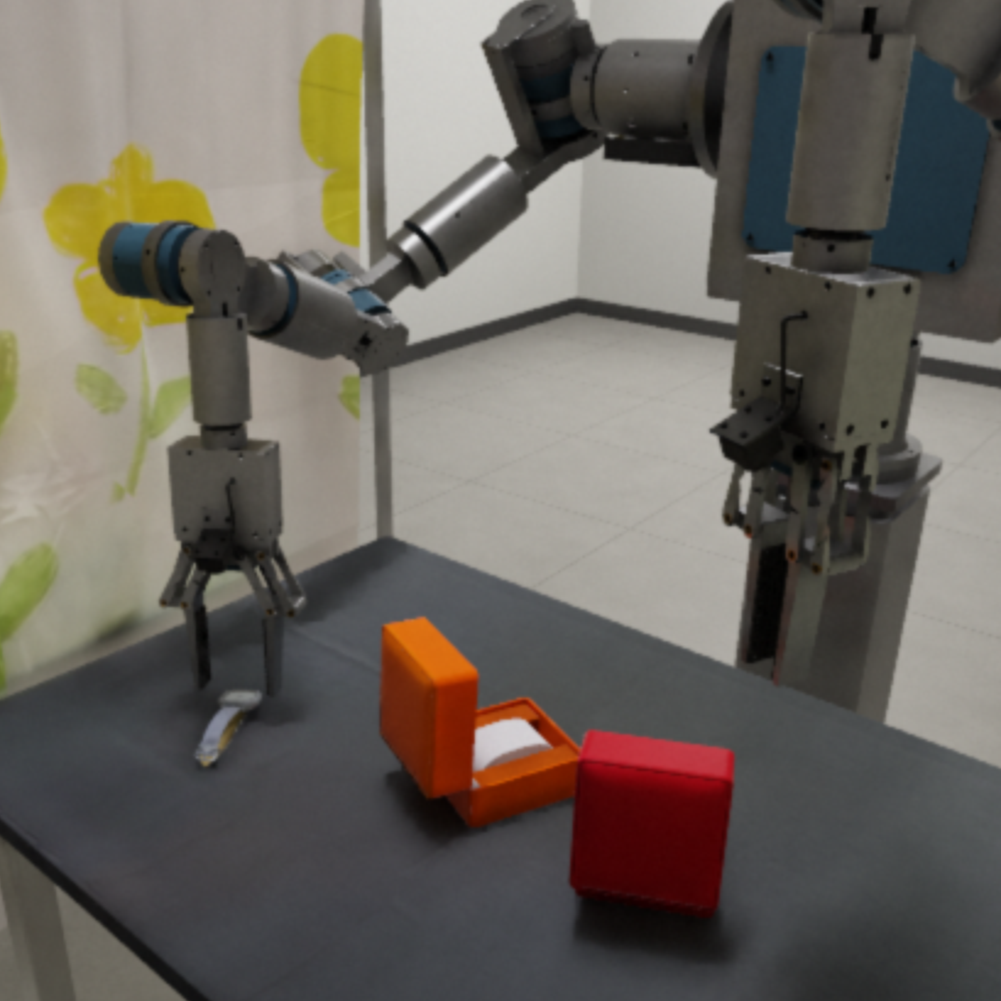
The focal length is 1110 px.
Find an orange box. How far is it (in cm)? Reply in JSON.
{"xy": [441, 759], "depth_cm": 81.3}
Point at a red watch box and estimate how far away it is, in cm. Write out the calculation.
Pixel: (654, 838)
Endpoints: (638, 905), (660, 739)
Apparent size = √((660 − 638)² + (905 − 739)²) = 167 px
True size ≈ 11.3 cm
Distance from the camera = focal length × true size ÷ apparent size = 1110 × 11.3 ÷ 167 = 75.1 cm
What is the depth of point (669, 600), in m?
2.832
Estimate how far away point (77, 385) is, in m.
1.003
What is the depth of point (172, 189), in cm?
105.0
